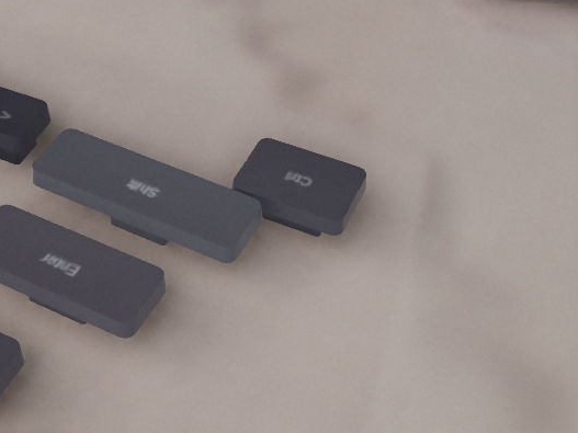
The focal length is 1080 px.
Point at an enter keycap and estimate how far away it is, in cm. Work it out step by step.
Position in the image: (53, 262)
Edges: (47, 308), (79, 233)
Apparent size = sqrt((79 - 47)**2 + (308 - 233)**2) = 82 px
Actual size ~ 1.6 cm
Depth = focal length * actual size / apparent size = 1080 * 1.6 / 82 = 21.1 cm
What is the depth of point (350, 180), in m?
0.227
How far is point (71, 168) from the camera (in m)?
0.230
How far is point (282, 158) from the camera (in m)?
0.232
